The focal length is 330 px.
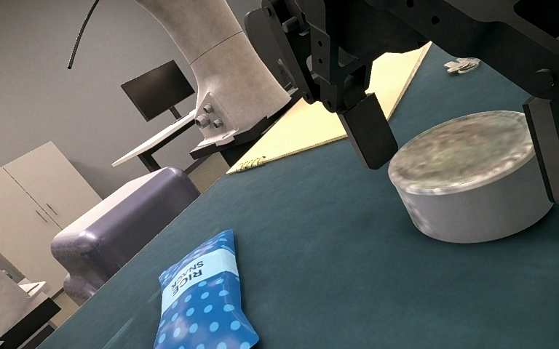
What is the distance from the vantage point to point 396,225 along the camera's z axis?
162mm

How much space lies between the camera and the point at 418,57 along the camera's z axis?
0.398m

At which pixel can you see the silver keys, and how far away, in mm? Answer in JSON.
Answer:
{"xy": [471, 64], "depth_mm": 285}

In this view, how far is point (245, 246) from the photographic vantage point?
8.95 inches

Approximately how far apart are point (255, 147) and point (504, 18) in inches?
14.90

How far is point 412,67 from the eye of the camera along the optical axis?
1.224 ft

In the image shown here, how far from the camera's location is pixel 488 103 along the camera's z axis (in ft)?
0.712

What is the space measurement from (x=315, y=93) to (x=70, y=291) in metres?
0.609

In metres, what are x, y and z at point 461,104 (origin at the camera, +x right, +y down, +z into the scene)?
(0.132, -0.051, 0.237)

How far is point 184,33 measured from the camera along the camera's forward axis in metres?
0.519

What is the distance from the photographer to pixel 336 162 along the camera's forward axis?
26.8 cm

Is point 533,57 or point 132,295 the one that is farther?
point 132,295

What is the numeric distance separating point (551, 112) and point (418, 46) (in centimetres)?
4.2

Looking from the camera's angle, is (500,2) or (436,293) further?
(436,293)

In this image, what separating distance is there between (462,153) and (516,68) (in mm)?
52

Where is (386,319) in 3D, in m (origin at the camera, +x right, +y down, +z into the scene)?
(0.039, 0.053, 0.121)

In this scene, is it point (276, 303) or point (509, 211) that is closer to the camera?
point (509, 211)

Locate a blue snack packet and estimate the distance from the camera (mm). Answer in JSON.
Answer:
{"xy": [199, 294], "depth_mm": 172}

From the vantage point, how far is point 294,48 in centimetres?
16.9

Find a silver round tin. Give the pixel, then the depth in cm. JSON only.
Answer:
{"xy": [528, 195], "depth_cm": 11.7}
